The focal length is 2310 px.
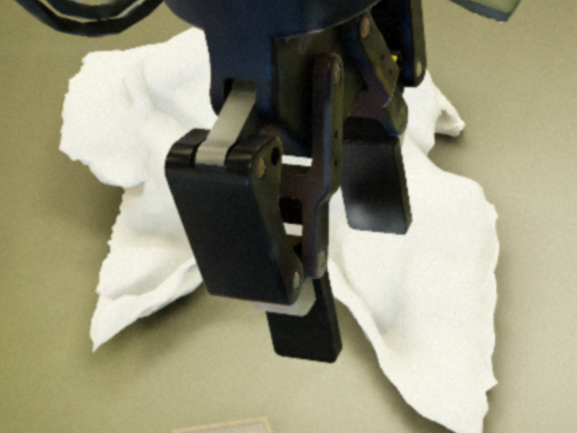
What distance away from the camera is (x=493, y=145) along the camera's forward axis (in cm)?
120.1

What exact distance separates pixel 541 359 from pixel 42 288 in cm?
26.8

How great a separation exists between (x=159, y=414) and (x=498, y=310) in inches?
6.90

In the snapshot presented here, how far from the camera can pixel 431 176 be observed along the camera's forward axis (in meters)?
1.151

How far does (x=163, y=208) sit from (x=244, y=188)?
1.725 ft

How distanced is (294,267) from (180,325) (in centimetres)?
49.4

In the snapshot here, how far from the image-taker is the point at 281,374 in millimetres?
1142

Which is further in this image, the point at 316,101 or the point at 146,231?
the point at 146,231

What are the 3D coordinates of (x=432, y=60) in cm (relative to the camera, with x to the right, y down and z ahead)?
(7.8, -8.4, 124.5)

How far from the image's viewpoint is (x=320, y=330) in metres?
0.725

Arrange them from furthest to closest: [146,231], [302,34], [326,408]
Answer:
[146,231]
[326,408]
[302,34]

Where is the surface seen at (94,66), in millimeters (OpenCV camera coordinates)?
(-102, -79, 1228)

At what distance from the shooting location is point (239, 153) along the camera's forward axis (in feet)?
2.138

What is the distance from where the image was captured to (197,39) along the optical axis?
1154 millimetres

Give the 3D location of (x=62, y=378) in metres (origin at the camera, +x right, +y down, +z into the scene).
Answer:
(-0.114, 0.082, 1.169)

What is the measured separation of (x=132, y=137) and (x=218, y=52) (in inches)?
20.06

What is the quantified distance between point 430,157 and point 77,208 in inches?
7.49

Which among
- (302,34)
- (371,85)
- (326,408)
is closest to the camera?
(302,34)

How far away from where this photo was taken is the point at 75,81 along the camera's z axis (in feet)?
3.983

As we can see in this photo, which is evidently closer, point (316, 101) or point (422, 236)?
point (316, 101)

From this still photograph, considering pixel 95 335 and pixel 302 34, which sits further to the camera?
pixel 95 335

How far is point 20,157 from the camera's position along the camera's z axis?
1.265 meters

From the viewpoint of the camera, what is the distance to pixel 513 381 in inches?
43.72
